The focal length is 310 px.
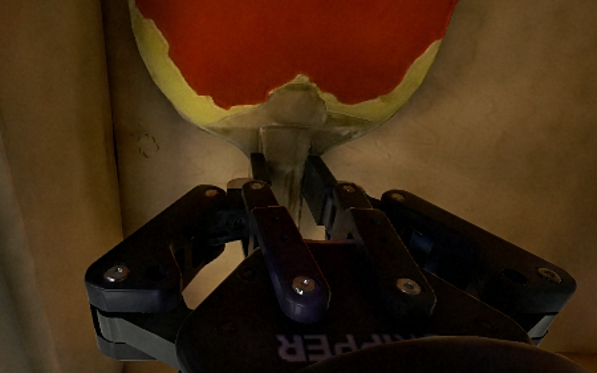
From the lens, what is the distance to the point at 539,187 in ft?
0.81

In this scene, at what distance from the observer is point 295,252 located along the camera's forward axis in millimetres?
85

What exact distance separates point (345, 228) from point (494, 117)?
0.509ft

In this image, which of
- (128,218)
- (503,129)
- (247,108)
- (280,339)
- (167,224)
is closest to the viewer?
(280,339)

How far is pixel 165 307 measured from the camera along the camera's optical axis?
7.5 cm

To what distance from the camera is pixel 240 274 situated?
0.275 ft

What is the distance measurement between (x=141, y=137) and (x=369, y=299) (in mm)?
157

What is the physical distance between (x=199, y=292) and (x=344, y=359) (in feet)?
0.74

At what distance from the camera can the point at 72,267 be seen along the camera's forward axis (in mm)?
135

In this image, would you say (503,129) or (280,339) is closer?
(280,339)

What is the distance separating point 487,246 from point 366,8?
0.357ft

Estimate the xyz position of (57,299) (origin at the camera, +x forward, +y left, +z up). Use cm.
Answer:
(12.4, 10.7, -5.0)

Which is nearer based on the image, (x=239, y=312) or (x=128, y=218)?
(x=239, y=312)

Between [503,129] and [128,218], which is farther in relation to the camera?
[503,129]

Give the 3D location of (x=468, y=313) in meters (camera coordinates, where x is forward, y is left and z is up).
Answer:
(0.087, -0.040, -0.031)

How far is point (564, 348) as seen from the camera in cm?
35.0

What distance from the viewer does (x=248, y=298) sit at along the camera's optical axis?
7.8 cm

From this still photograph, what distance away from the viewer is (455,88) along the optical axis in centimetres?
20.0

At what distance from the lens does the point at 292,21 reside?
13.9 cm

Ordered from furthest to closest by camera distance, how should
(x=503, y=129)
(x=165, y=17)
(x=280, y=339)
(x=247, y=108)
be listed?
(x=503, y=129)
(x=247, y=108)
(x=165, y=17)
(x=280, y=339)

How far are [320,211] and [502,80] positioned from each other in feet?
0.47

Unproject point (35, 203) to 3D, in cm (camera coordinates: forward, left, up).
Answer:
(10.1, 9.8, -0.7)

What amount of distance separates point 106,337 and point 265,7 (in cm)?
13.8
